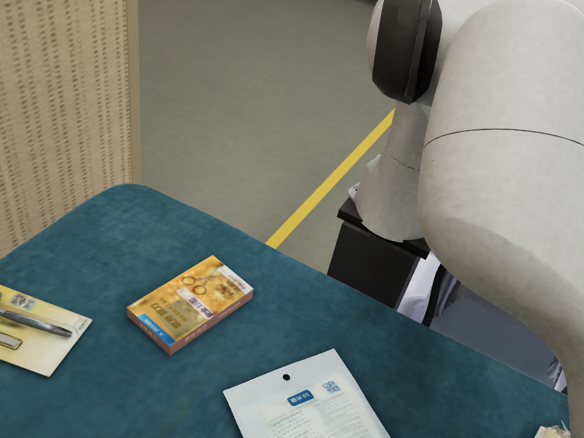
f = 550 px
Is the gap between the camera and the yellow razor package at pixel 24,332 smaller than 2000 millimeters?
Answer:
Yes.
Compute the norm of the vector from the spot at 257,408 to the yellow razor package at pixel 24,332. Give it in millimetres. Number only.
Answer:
309
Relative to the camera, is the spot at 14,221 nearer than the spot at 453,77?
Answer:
No.
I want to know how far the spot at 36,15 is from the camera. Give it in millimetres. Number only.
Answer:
1020
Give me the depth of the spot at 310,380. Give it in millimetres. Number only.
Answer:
701
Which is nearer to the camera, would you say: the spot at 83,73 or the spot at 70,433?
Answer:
spot at 70,433
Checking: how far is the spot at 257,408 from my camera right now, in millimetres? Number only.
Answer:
659
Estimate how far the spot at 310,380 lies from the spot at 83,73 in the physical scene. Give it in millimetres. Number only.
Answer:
848
